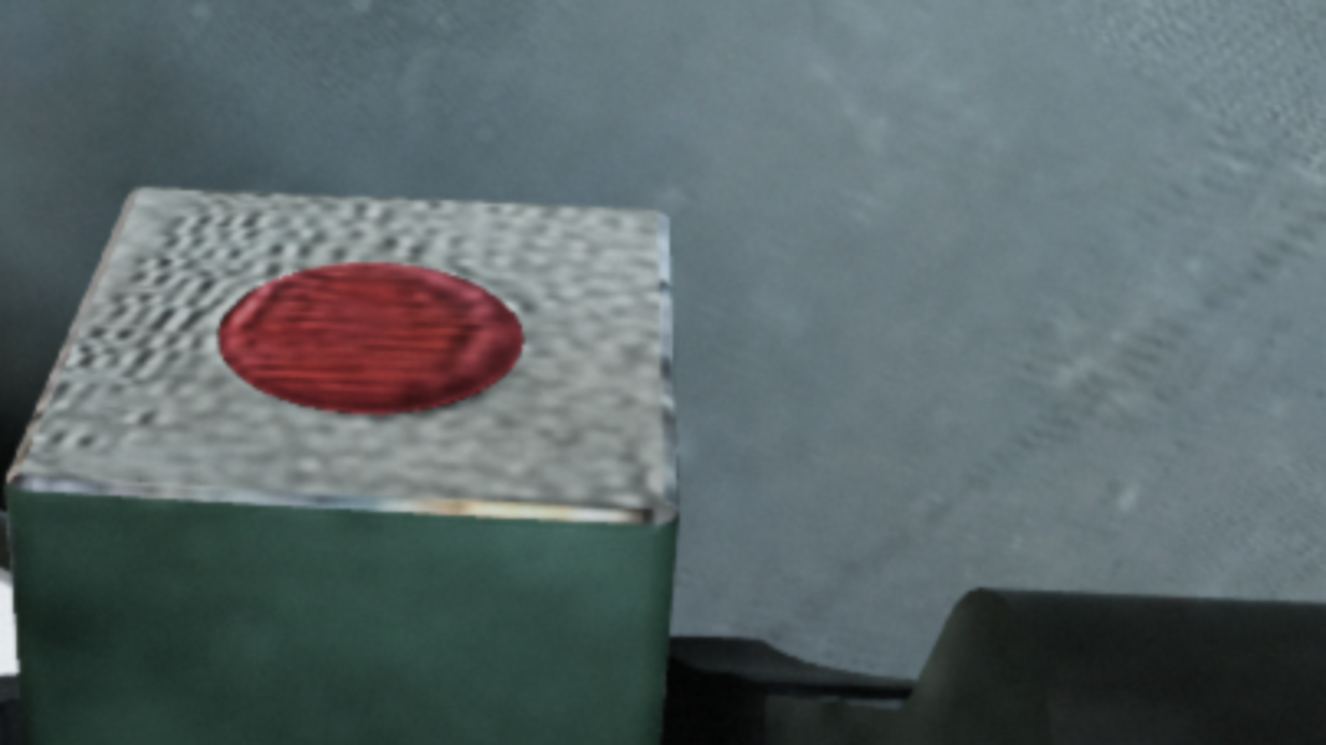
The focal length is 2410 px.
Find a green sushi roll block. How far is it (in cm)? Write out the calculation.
Pixel: (477, 382)
Opposite edges: (10, 470), (679, 515)
Size in the image = sqrt((679 - 10)^2 + (515 - 470)^2) = 671 px
Physical size ≈ 3.6 cm
Distance = focal length * physical size / size in the image = 2410 * 3.6 / 671 = 12.9 cm
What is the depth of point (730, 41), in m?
0.244
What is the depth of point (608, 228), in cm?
15.7
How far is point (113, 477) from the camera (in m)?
0.131
